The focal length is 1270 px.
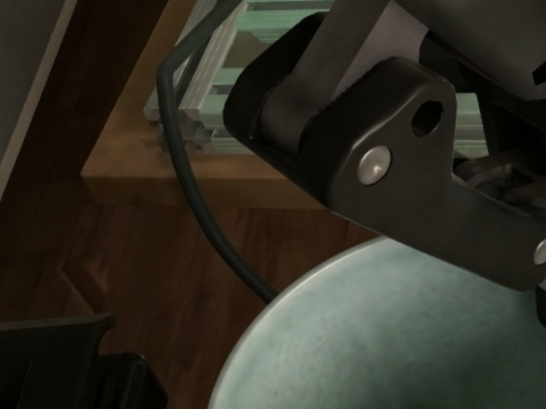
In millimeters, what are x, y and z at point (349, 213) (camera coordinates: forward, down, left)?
(172, 1, -10)

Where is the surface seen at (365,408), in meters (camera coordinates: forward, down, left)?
(0.285, 0.046, -0.021)

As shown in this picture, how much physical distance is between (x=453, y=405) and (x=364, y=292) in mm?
43

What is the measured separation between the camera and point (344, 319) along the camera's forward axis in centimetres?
27.1

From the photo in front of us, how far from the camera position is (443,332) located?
10.96 inches

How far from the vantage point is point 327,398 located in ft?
0.908

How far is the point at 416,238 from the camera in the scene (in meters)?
0.184

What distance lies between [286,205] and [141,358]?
0.269 meters

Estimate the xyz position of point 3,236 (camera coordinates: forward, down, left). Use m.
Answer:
(2.031, 0.050, 0.421)

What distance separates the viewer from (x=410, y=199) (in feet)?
0.586

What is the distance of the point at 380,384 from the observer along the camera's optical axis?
284 mm

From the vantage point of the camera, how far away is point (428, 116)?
176mm

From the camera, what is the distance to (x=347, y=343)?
274 millimetres

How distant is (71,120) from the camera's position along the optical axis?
2189 mm

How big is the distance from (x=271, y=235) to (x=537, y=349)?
1.595 meters
